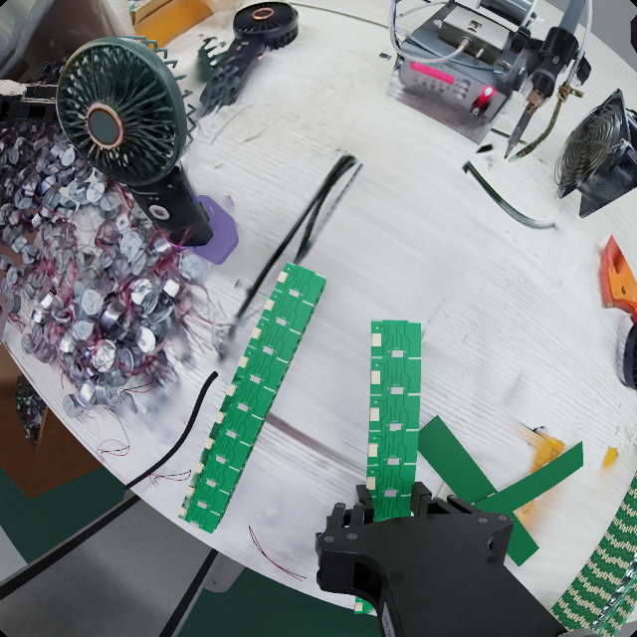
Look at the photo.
Q1. What is the depth value of the solder feeder at pixel (518,66)? Answer in inches.
A1. Approximately 6.4 inches.

Q2. Assess if the circuit board strip at pixel (386,355) is at a larger distance from the camera than the black handheld fan at pixel (231,73).
A2. No.

Q3. Estimate how far from the lens the green handheld fan at pixel (105,101) is. Answer in inches.
A3. I'd estimate 3.5 inches.

Q4. What distance is the orange angular block at pixel (621,289) from the camera at? Answer in inches.
A4. I'd estimate 8.8 inches.

Q5. Is the spot at (227,0) further back in the scene than the spot at (172,176)?
A5. Yes.

Q6. The spot at (162,8) is how far from the camera? Answer in inches.
A6. Somewhere near 8.4 inches.

Q7. How far does the spot at (129,589) lie from the point of view of this shot? Answer in inches.
A7. Looks like 10.5 inches.

Q8. Is it the spot at (211,82) or the spot at (369,521) that's closer to the camera?
A8. It's the spot at (369,521).

